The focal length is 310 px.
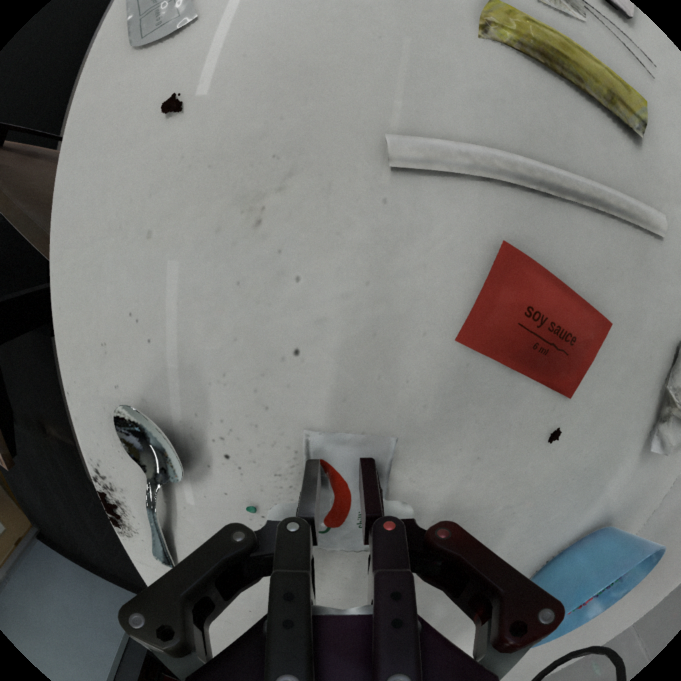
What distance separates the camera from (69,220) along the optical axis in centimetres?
10.2

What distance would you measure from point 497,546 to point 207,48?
0.346 metres

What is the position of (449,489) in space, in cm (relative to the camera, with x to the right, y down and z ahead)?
(6.1, 8.3, 15.1)

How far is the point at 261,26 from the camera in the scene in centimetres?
7.9

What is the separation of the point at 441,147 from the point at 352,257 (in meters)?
0.055

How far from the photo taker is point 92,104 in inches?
3.29

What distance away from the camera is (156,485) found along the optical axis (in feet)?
0.461

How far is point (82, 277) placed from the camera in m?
0.112

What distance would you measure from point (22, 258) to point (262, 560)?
4.494 ft

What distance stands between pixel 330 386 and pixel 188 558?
0.088 metres

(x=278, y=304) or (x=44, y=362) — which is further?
(x=44, y=362)

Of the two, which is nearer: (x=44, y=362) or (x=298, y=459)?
(x=298, y=459)

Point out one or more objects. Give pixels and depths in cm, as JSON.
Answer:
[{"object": "red flat packet", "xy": [535, 306], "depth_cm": 11.4}, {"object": "white wrapped straw", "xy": [444, 151], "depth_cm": 9.5}, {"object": "metal spoon", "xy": [137, 435], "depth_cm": 13.3}, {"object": "yellow packet", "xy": [503, 33], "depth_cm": 7.5}]

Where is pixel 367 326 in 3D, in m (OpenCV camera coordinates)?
(0.011, -0.006, 0.121)

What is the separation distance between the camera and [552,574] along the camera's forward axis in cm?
17.3

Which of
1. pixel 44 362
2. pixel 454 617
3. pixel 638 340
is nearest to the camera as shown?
pixel 638 340

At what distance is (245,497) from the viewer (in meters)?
0.152

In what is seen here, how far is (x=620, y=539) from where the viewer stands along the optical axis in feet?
0.499
